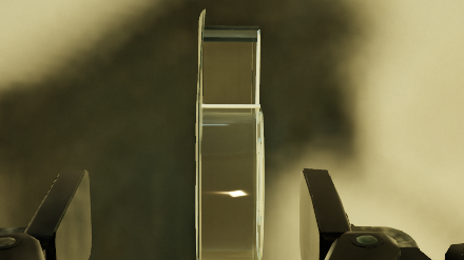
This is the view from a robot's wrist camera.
In the image from the wrist camera, what shift lines the gripper up on the clear tape pack near (224,73) in centimeters? Reply in plain English.
Adjust 0.6cm to the right and 0.1cm up.

You're trying to reach the spot at pixel (21,28). Move left or right? Reply in plain English.
I'd say left.

What's the approach distance from the fingertips to the clear tape pack near (224,73) in centimeters? Reply in plain English.
13.3cm in the pointing direction.

Along the approach direction, how far must the gripper still advance to reach the spot at pixel (21,28) in centimeters? Reply in plain English.
The spot at pixel (21,28): 15.6cm.

